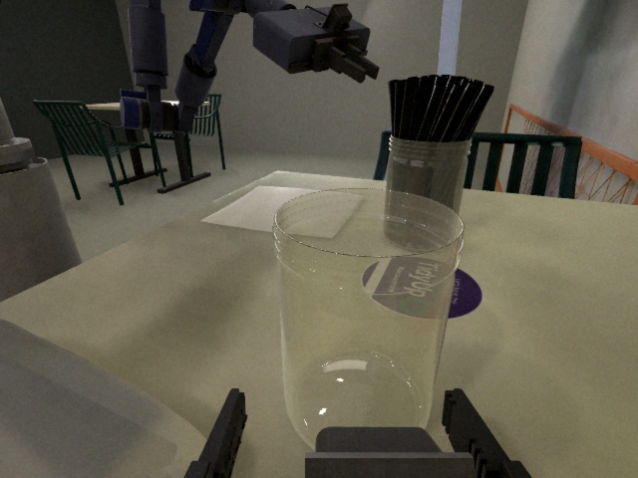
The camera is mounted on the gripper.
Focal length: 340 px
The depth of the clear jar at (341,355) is 0.16 metres.
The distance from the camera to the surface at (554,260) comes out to 0.41 metres.
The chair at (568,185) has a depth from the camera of 0.86 metres.
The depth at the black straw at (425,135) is 0.37 metres.
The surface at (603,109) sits 1.18 metres from the camera.
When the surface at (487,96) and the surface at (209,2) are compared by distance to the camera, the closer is the surface at (487,96).
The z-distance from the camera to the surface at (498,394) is 0.24 metres.
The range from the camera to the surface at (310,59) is 0.47 metres.
